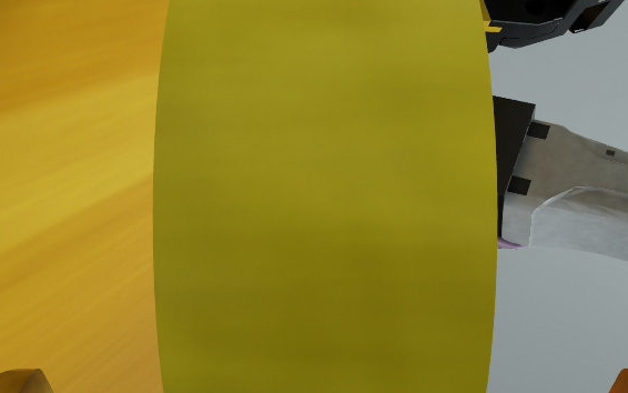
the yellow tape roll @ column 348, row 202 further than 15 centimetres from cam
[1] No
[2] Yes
1
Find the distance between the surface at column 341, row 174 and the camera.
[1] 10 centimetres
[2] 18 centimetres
1
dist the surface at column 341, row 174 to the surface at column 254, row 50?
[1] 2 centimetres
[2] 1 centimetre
1
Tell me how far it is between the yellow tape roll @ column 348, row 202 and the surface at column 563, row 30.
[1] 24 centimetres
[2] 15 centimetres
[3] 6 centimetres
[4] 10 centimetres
2
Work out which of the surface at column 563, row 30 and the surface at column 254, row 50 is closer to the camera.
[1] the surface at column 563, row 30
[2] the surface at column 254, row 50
2
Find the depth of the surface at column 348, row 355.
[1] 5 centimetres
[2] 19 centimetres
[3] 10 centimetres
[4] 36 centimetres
3
